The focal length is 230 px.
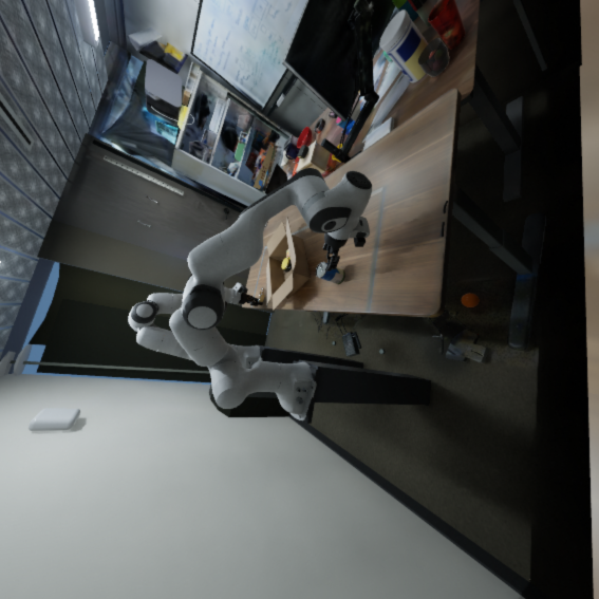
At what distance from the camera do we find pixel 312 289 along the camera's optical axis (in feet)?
3.689

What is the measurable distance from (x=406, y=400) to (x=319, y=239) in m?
0.968

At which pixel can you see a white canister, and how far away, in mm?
(403,33), 856 mm

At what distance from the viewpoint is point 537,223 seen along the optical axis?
1.196m

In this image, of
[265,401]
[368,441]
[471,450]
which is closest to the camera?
[471,450]

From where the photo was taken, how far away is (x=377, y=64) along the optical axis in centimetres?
126.1

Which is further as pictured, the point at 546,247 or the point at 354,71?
the point at 546,247

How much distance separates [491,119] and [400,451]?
73.26 inches

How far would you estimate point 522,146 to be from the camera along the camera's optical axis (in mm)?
1332

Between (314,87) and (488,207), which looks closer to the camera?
(314,87)

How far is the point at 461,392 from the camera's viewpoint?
131.5cm

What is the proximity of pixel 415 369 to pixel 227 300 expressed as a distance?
4.073ft

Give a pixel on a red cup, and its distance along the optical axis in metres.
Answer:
(446,8), 0.791 metres

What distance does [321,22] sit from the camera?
3.017 feet

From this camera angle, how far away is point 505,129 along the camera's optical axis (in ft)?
4.017

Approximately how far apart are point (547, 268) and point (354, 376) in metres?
1.031

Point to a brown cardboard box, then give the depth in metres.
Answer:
[275, 279], 1.315 metres

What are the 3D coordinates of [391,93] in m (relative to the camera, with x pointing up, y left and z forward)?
(0.978, -0.422, 1.115)

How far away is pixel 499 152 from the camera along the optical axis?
1.434 m

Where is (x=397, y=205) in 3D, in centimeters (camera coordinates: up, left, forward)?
(32.8, -33.1, 82.8)
